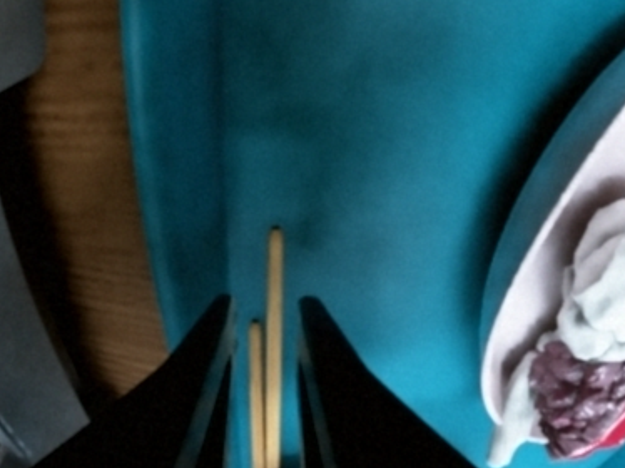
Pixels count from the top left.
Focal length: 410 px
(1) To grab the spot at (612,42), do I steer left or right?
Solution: right
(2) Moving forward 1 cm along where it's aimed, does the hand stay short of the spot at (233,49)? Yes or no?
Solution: yes
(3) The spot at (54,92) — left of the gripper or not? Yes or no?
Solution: yes
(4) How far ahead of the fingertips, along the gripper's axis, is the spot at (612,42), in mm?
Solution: around 14 mm
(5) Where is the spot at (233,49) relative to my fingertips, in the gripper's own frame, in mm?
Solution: 7 mm left, then 59 mm up, then 22 mm forward
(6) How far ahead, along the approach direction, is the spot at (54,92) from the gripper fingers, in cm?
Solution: around 2.9 cm
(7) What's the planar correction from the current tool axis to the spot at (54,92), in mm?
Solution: 59 mm left, then 50 mm up
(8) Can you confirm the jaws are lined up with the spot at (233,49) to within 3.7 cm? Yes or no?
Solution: no
